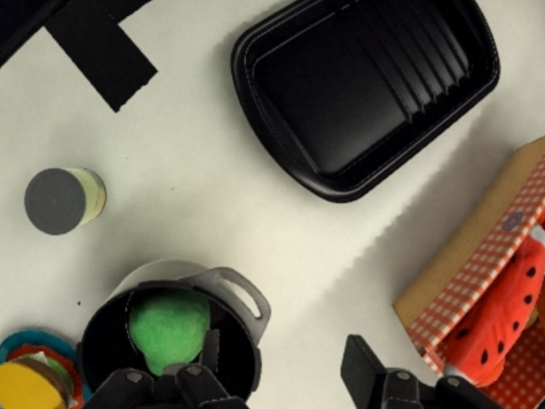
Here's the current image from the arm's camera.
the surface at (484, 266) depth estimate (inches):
10.1
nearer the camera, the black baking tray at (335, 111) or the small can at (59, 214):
small can
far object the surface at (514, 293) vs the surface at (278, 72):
surface at (278, 72)
